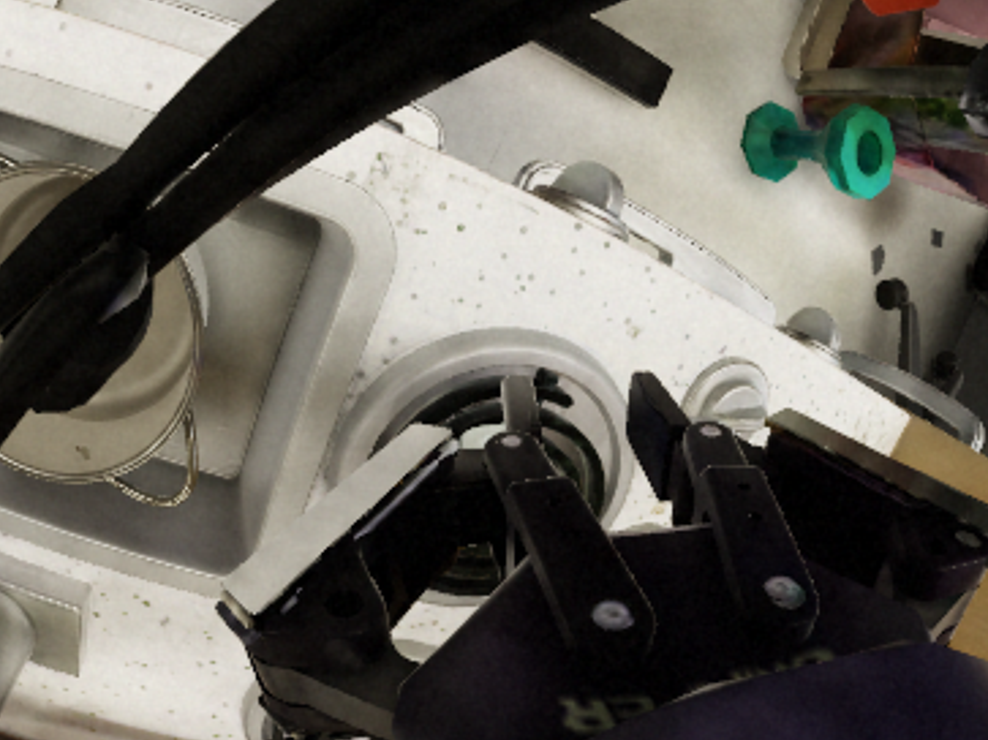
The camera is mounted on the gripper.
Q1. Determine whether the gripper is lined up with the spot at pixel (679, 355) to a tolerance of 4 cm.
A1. No.

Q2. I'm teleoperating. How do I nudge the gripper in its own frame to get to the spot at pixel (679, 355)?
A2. Right by 6.2 cm, down by 1.9 cm and forward by 8.4 cm.

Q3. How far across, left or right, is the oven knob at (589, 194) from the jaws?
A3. Right by 2.4 cm.

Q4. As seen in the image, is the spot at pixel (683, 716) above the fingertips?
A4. No.

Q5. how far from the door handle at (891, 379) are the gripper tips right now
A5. 37.1 cm.

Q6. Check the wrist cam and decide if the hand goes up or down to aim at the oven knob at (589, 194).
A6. Up.

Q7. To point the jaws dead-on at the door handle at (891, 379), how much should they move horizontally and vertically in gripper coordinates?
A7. Right by 29.9 cm and down by 8.5 cm.

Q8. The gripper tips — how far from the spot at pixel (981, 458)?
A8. 30.6 cm.

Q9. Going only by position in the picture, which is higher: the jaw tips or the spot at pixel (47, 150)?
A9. The spot at pixel (47, 150).

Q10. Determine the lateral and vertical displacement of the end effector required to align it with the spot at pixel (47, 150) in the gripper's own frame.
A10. Left by 22.2 cm and up by 8.5 cm.

